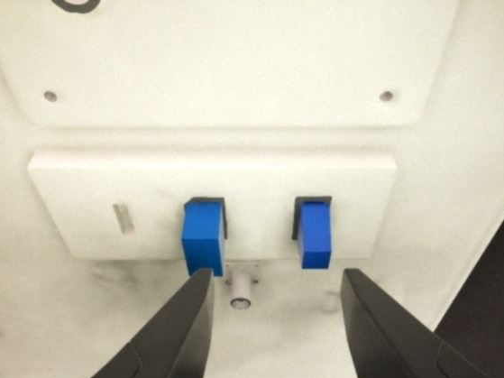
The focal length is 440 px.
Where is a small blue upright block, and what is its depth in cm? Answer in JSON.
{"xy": [311, 233], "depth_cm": 14.3}
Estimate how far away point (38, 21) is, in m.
0.10
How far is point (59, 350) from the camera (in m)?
0.25
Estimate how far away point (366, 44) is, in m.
0.11
